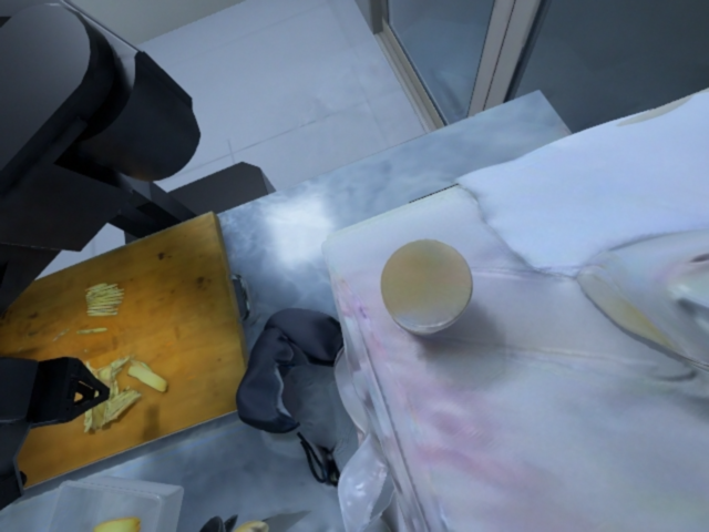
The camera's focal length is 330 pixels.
**Depth check: which is nearer the camera, the white flat sheet at pixel column 598, row 193 or the wooden cutting board at pixel column 181, row 317?**
the white flat sheet

**I'd like to know the distance between the wooden cutting board at pixel column 181, row 317 and the white flat sheet at pixel column 598, row 193. Measure in centimeters. Round it.**
59 cm

**what is distance of the clear plastic container at pixel column 86, row 504 to the camera
Measure in centimeters. Round it.**
49 cm

**Which has more distance from the camera: the surface at column 502, row 429 or the surface at column 36, row 318?**
the surface at column 36, row 318

**Guess how far the surface at column 481, row 529 is from the lens. Measure in centimeters. Round it.**
21 cm

**distance from the clear plastic container at pixel column 86, row 504 to the surface at column 676, row 336, in centimeters? Round it.**
74 cm

**Tell which is farther away: the surface at column 50, row 183 or the surface at column 92, row 454.**
the surface at column 92, row 454

**Estimate the distance between the camera and the surface at column 676, row 336. Measure in centimeters. Round it.**
22 cm

